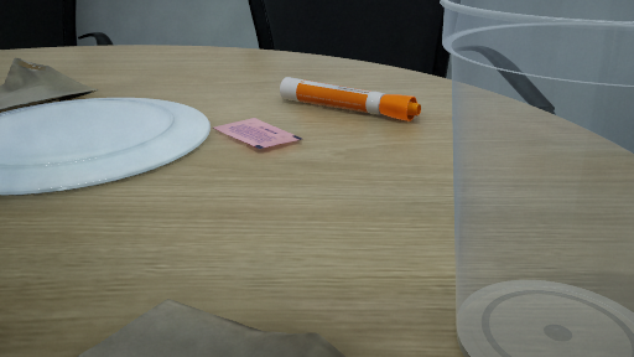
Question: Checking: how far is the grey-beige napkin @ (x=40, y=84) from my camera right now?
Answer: Approx. 20.1 in.

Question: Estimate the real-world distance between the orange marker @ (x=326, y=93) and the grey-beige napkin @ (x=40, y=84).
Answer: Approx. 10.3 in.

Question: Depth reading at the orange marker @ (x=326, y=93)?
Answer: Approx. 17.6 in.

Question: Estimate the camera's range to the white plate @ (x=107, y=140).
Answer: Approx. 14.2 in.

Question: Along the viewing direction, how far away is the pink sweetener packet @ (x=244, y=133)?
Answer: Approx. 15.5 in.

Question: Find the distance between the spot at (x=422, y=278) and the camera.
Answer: Approx. 9.2 in.

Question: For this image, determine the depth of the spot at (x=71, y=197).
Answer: Approx. 12.2 in.

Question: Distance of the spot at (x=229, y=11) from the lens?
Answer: Approx. 57.2 in.

